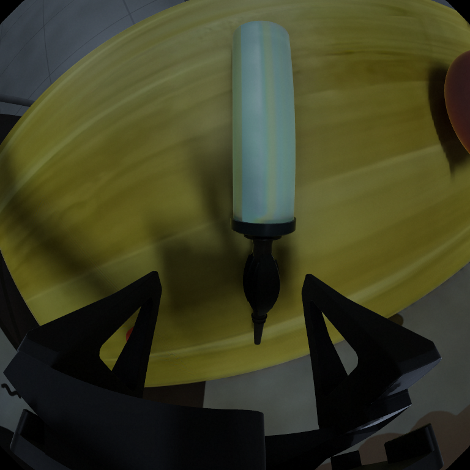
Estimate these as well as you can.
For the tool to point directly at pixel <228, 146>, does it move up or down in the camera picture?
Up.
Is pixel <328, 19> to the gripper's left or to its right?
I'd say right.
Along the hand's own axes, what displacement gets it to pixel <193, 95>?
About 3.8 centimeters left, 10.5 centimeters up and 12.1 centimeters forward.
How much farther forward along the gripper's axis is pixel <328, 19> than the fingertips?
Close to 14.8 centimeters.
What distance separates pixel <228, 146> from the camera?
Estimated at 18.0 centimeters.
How far is pixel <228, 146> displaced sideways from the gripper fingers?
Estimate: 0.5 centimeters left.
